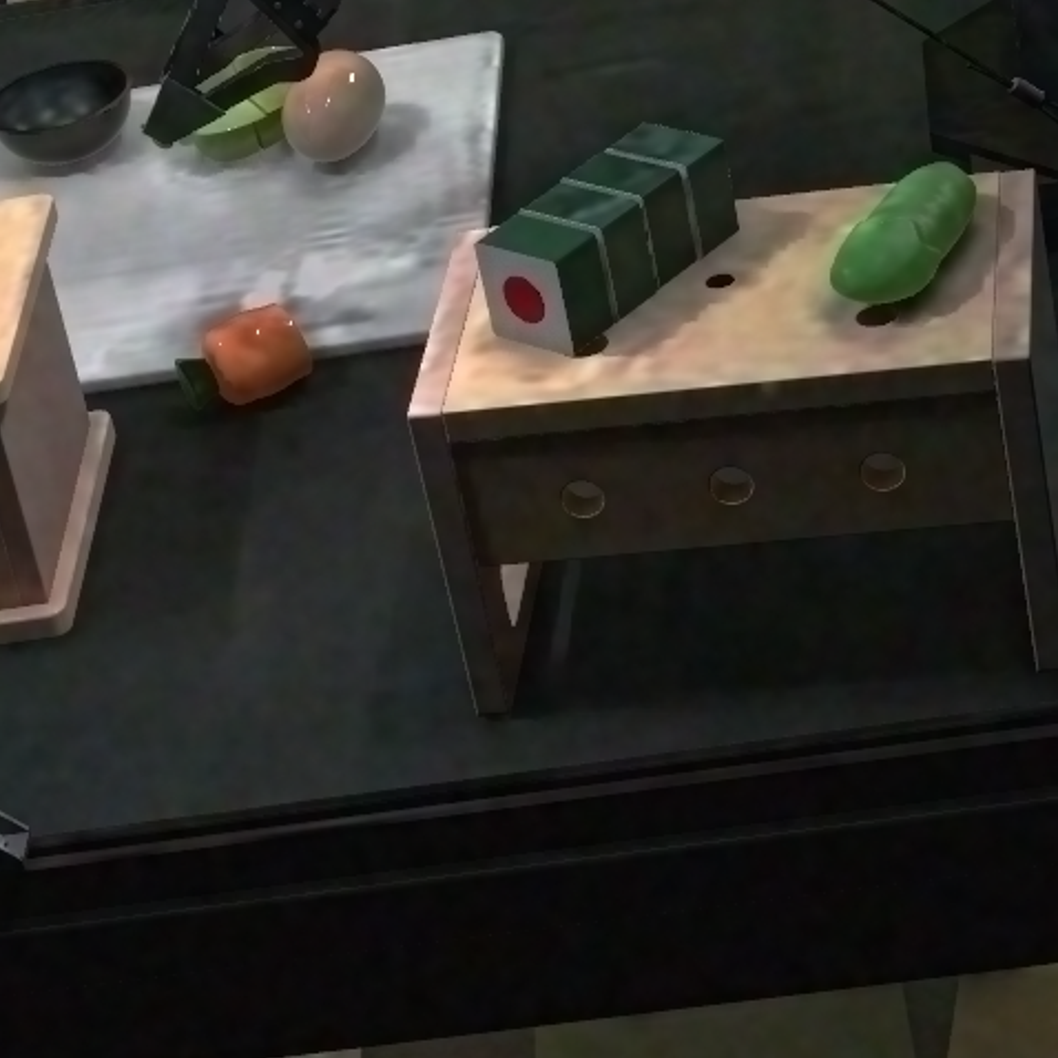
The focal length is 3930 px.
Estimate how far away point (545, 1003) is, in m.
1.35
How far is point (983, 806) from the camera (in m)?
1.26
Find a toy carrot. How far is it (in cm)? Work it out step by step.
Pixel: (262, 357)
Opposite edges: (183, 389), (298, 331)
Span in the image = √((298 − 183)² + (389 − 331)²) = 129 px
Real span ≈ 5.3 cm
Depth = focal length × real span ÷ span in the image = 3930 × 5.3 ÷ 129 = 161.5 cm
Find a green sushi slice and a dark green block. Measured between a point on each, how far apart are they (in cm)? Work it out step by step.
Green sushi slice: at (627, 173), depth ≈ 133.2 cm
Dark green block: at (702, 162), depth ≈ 133.4 cm
Offset in the image plane ≈ 2.6 cm
Depth offset = 133.4 − 133.2 = 0.2 cm
Straight-line distance = √(offset in the image plane² + depth offset²) = √(2.6² + 0.2²) = 2.6 cm
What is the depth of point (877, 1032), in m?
2.34
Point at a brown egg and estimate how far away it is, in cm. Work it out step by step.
Pixel: (326, 116)
Opposite edges: (292, 147), (373, 66)
Span in the image = √((373 − 292)² + (147 − 66)²) = 115 px
Real span ≈ 5.3 cm
Depth = focal length × real span ÷ span in the image = 3930 × 5.3 ÷ 115 = 181.1 cm
